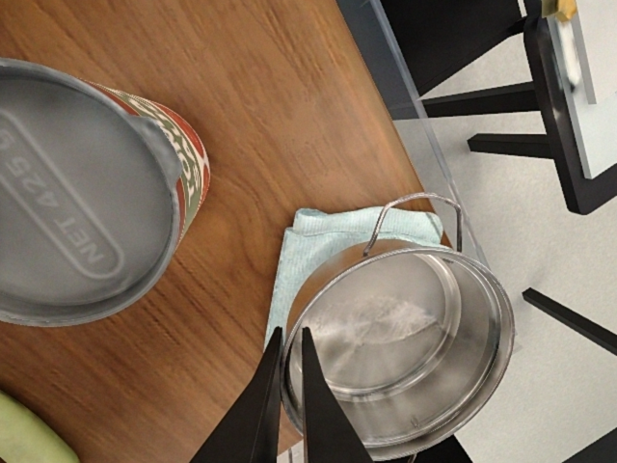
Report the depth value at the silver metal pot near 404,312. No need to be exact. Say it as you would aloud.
Fifteen centimetres.
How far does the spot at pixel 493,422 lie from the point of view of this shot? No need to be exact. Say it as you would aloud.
One hundred thirty-six centimetres.
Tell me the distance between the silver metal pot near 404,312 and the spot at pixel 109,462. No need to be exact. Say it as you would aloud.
Twenty-two centimetres.
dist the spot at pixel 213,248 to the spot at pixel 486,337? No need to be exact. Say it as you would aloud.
Fourteen centimetres.
